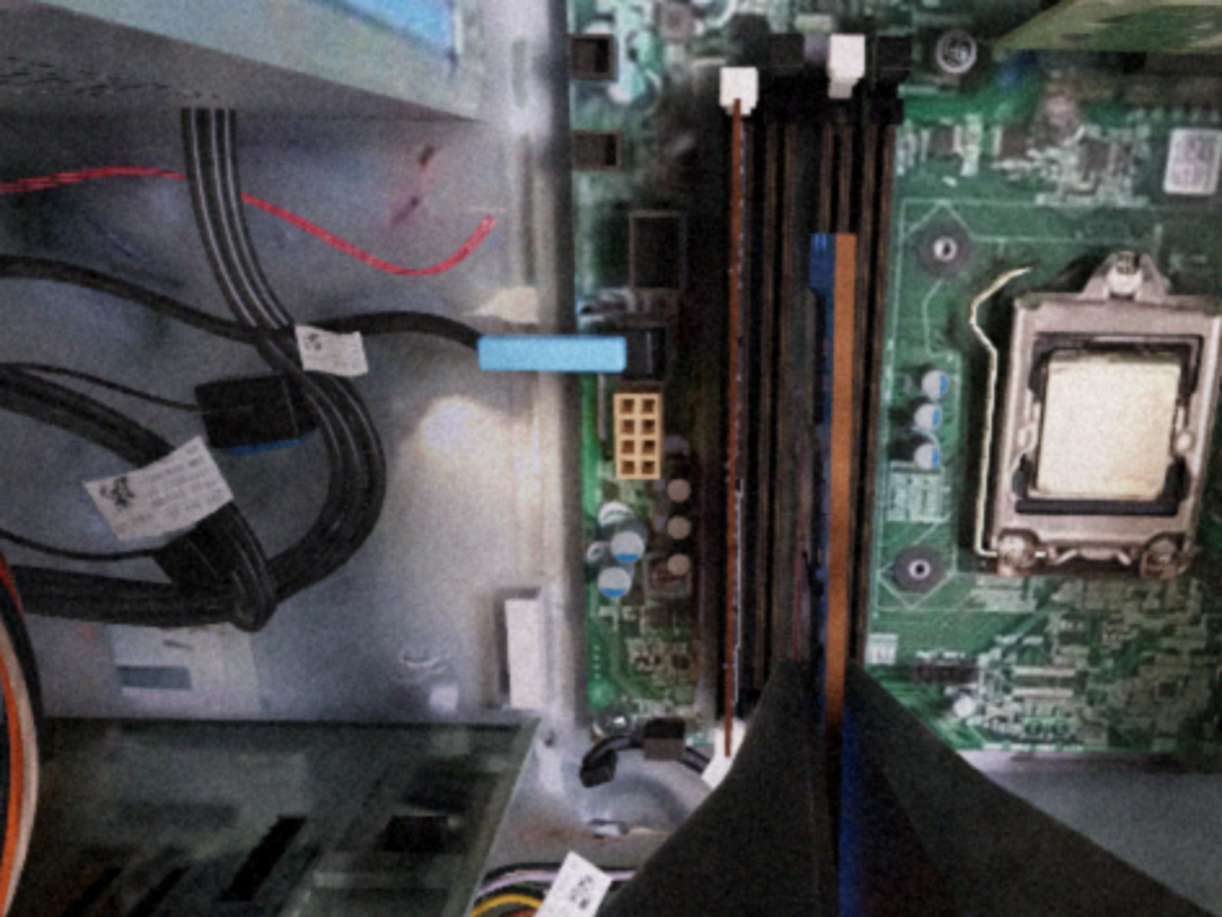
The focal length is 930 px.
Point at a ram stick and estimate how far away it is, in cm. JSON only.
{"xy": [824, 317], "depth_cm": 7.9}
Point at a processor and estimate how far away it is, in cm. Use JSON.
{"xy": [1137, 384], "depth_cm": 20.3}
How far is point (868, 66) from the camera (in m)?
0.19
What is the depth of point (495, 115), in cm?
20.3
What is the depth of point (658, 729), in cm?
23.0
